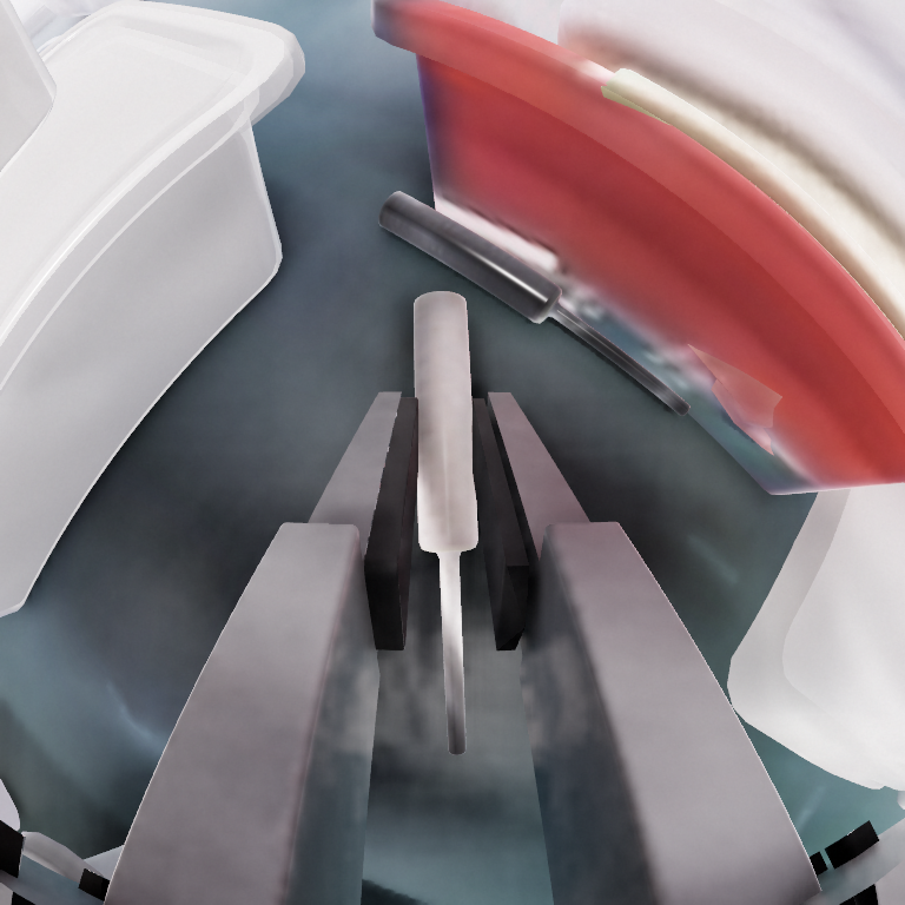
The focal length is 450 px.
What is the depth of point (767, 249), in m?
0.042
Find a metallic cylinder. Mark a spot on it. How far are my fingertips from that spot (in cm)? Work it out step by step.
Where the fingertips would meet: pixel (444, 428), depth: about 8.1 cm
Metallic cylinder: pixel (440, 401), depth: about 7.7 cm
Ahead = object depth - fingertip depth = 7.7 - 8.1 = -0.4 cm
Right of the fingertips: about -0.1 cm
Down from the fingertips: about -0.5 cm
Distance = sqrt(ahead^2 + right^2 + down^2) = sqrt((-0.4)^2 + (-0.1)^2 + (-0.5)^2) = 0.6 cm
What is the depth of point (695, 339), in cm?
7.6
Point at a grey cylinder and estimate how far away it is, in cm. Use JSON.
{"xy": [497, 265], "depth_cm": 9.4}
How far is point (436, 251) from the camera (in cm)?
9.8
